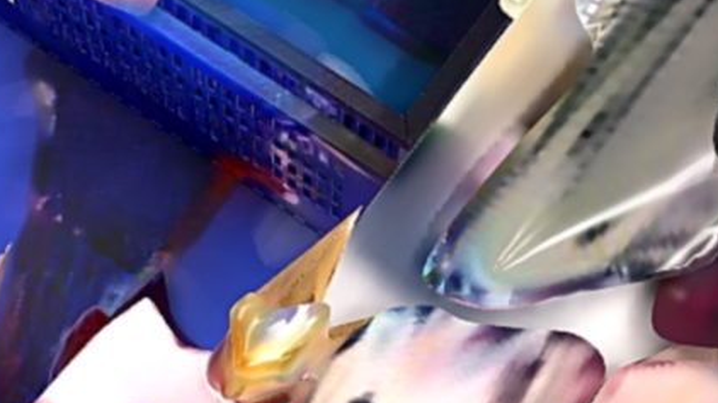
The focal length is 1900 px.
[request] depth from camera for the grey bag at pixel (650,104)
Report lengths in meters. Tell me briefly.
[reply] Somewhere near 1.74 m.
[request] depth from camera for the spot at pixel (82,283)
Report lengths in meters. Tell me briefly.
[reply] Somewhere near 2.19 m.
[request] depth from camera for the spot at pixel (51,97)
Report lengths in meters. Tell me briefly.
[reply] Somewhere near 2.27 m.
